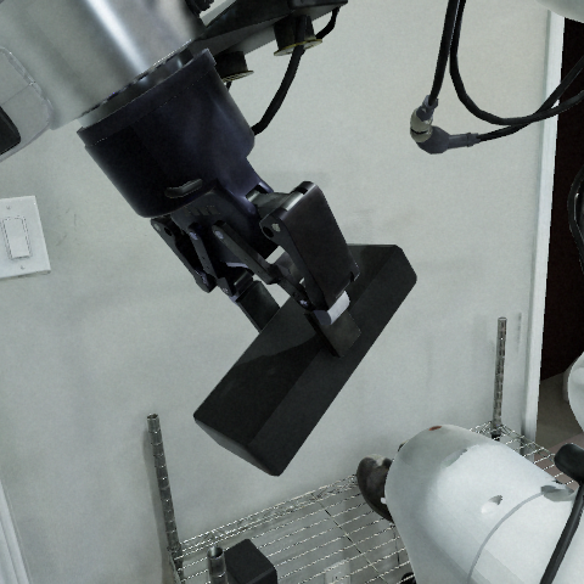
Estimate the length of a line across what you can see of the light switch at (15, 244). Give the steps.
Actual span ≈ 12.2 cm
Edge pixels: (6, 198), (22, 274)
Span in the image = √((22 − 6)² + (274 − 198)²) = 78 px
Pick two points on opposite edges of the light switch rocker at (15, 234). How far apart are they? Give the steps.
Actual span ≈ 5.9 cm
Edge pixels: (12, 219), (20, 256)
Span in the image = √((20 − 12)² + (256 − 219)²) = 38 px
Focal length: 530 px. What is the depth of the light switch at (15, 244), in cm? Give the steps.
Distance = focal length × actual span ÷ span in the image = 530 × 12.2 ÷ 78 = 82.9 cm
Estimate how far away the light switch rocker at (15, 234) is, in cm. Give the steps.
Distance = focal length × actual span ÷ span in the image = 530 × 5.9 ÷ 38 = 82.3 cm
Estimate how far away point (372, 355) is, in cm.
126.1
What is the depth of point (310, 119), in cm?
104.4
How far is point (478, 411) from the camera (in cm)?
149.2
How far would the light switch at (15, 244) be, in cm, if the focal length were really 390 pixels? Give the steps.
Distance = focal length × actual span ÷ span in the image = 390 × 12.2 ÷ 78 = 61.0 cm
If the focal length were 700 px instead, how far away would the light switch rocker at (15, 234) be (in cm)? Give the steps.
Distance = focal length × actual span ÷ span in the image = 700 × 5.9 ÷ 38 = 108.7 cm
